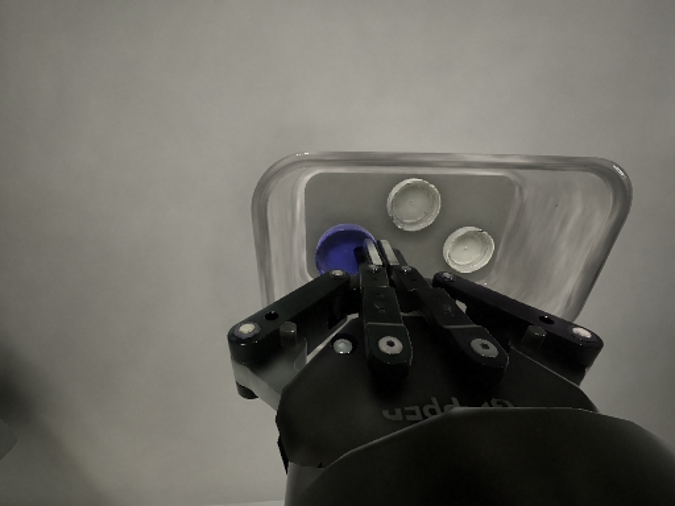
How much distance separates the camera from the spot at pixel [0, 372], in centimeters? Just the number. 21.8
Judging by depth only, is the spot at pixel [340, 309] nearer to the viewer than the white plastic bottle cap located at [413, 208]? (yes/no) Yes.
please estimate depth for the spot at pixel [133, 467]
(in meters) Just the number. 0.278
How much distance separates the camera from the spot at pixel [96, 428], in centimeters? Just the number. 25.1
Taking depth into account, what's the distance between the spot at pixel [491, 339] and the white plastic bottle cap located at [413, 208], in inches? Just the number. 4.4
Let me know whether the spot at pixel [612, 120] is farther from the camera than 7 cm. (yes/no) Yes.
